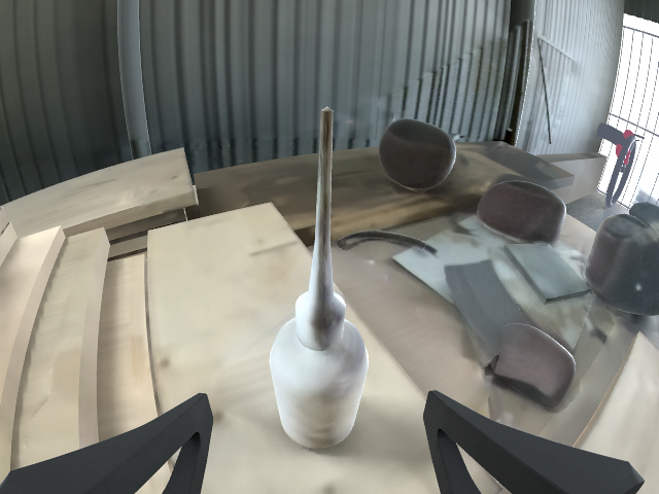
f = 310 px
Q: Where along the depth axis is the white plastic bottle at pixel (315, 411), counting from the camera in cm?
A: 10.9
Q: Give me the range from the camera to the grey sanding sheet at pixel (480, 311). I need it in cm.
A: 35.8
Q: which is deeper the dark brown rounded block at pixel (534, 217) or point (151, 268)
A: dark brown rounded block at pixel (534, 217)
